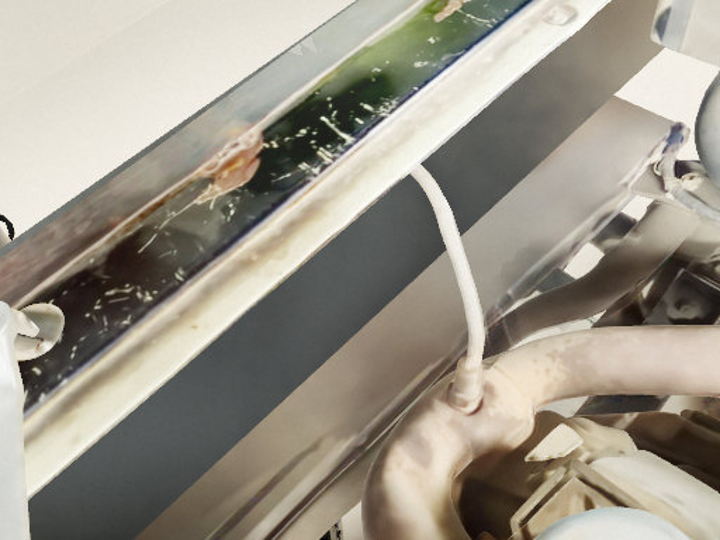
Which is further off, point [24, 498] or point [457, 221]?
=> point [457, 221]
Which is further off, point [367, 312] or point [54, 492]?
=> point [367, 312]
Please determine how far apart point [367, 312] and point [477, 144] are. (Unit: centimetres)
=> 16.6 cm
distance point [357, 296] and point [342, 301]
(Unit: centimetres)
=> 1.8 cm
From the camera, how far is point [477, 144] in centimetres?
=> 61.4 cm
